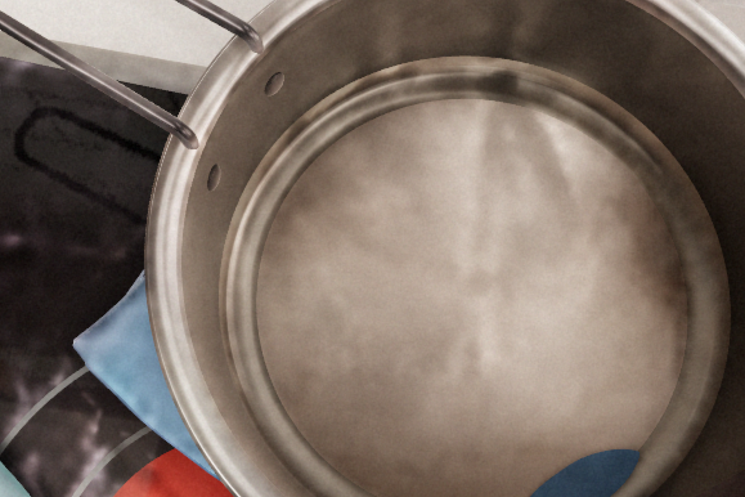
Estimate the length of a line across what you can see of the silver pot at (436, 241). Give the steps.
Real span ≈ 9.4 cm
Opposite edges: (151, 332), (711, 13)
Apparent span = √((711 − 151)² + (332 − 13)²) = 644 px
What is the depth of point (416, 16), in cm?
13.1
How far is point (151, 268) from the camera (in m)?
0.106
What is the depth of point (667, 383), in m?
0.140
